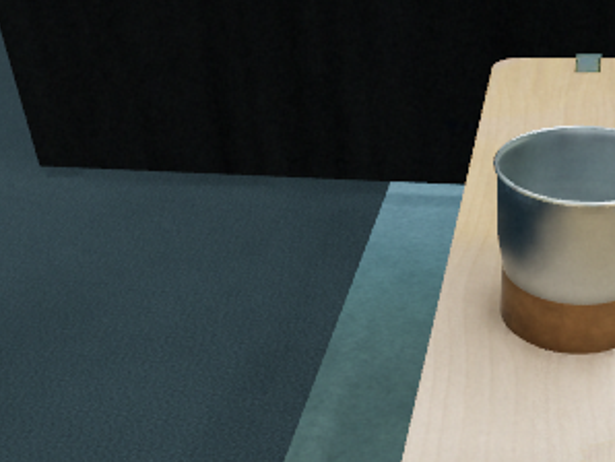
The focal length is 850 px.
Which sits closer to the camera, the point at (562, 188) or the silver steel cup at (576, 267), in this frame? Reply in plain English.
That's the silver steel cup at (576, 267).
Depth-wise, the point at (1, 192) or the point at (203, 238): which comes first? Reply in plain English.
the point at (203, 238)
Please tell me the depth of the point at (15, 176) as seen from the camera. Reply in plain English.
Roughly 6.7 feet.
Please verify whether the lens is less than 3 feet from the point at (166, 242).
nope
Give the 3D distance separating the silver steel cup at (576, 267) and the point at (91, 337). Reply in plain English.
Estimated: 3.9 feet.
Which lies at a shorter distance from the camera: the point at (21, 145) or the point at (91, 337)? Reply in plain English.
Pretty sure it's the point at (91, 337).
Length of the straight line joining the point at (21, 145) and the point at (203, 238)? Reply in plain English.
About 2.4 feet.
